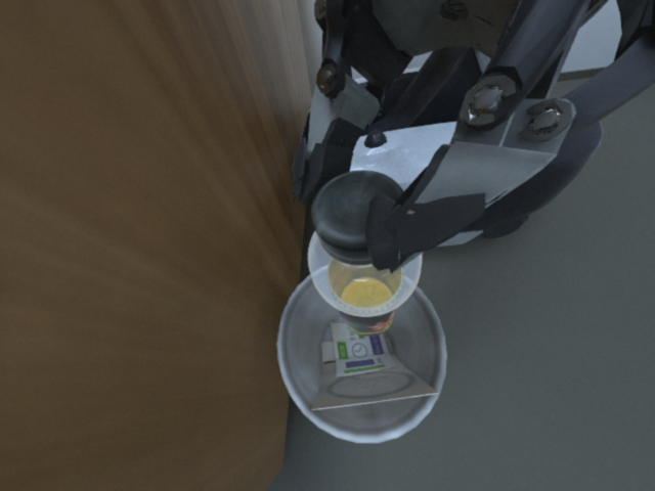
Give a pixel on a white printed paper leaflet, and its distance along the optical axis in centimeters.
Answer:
[353,355], 52.6 centimeters

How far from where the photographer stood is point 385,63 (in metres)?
0.081

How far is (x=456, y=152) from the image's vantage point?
0.044 m

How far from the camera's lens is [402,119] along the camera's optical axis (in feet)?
1.996

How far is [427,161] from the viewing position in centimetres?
42.1

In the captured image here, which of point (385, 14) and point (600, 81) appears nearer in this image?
point (600, 81)

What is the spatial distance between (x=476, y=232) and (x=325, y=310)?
0.456 m

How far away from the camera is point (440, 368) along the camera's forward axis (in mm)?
297

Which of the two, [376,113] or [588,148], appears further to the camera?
[588,148]

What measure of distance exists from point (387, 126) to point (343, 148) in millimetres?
670

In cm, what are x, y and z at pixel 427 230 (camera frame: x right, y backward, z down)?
(2.3, -4.7, -0.3)

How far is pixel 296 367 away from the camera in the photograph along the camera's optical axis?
1.180 feet

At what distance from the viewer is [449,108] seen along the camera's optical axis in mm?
497

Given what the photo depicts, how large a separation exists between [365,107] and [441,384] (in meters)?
0.356

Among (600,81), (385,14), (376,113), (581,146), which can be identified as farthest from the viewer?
(581,146)

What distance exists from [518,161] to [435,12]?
6.2cm

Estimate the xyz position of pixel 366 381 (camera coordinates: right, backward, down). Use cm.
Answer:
(7.3, -37.2, 25.0)

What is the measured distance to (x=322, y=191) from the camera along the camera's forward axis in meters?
0.090
